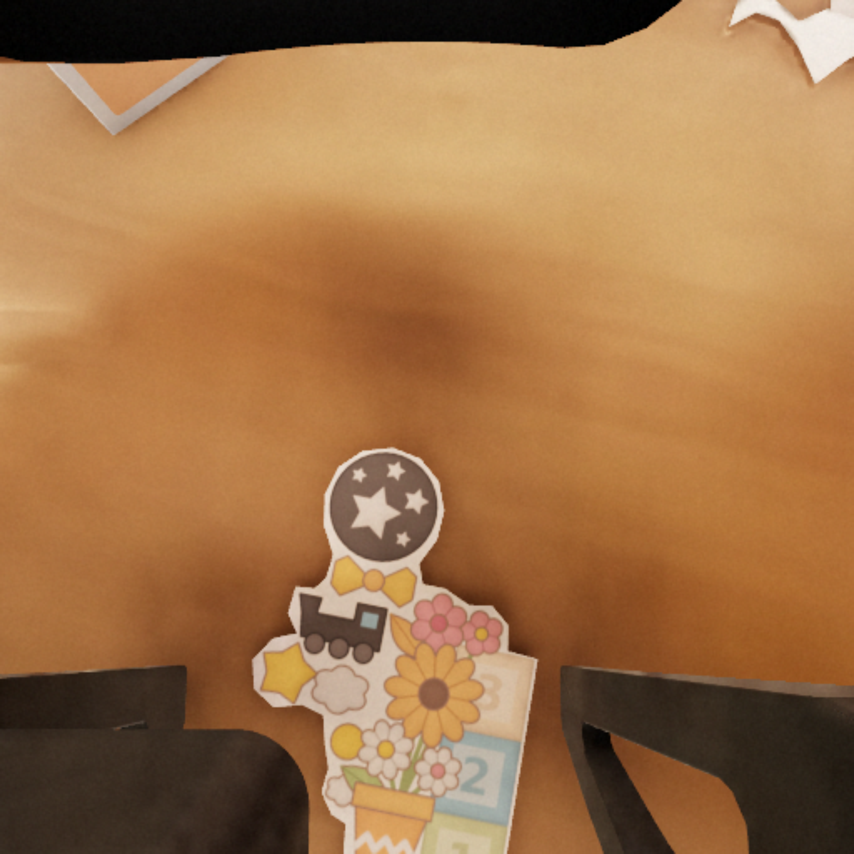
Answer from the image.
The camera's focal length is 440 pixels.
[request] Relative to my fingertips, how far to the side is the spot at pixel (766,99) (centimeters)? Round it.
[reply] Roughly 12 centimeters right.
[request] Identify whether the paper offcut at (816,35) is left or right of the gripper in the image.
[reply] right
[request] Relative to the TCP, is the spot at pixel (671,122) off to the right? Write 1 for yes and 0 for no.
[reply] 1
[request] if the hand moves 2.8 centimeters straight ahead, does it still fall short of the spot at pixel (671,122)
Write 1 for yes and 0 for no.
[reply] 0
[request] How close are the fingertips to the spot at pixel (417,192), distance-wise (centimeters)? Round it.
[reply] Something like 14 centimeters.
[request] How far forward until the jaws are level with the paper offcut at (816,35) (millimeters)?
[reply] Around 12 millimeters to go.
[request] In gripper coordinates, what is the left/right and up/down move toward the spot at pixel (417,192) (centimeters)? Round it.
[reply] You'd move 1 centimeter right and 14 centimeters up.
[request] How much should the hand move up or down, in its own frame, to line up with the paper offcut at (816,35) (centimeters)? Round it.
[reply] Shift 18 centimeters up.
